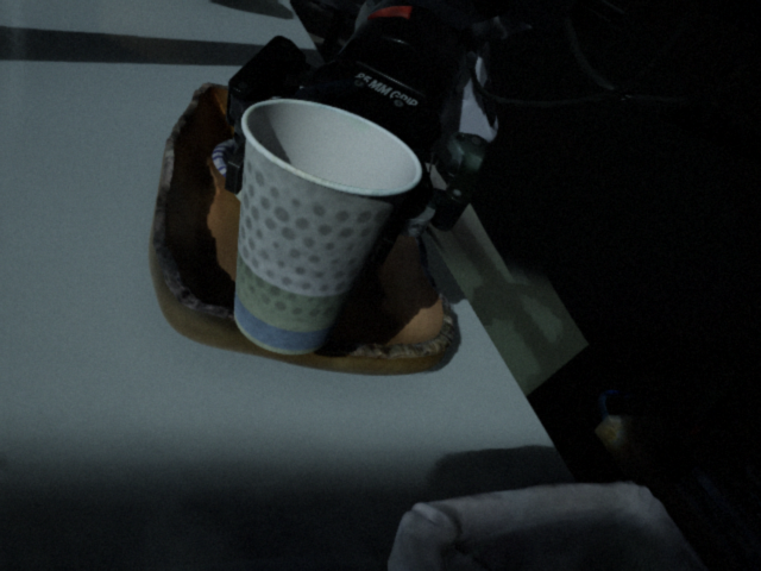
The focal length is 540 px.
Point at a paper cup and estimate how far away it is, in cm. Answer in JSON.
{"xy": [303, 231], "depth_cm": 24.3}
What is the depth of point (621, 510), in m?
0.322
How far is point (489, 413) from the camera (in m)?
0.479
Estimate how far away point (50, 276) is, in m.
0.402
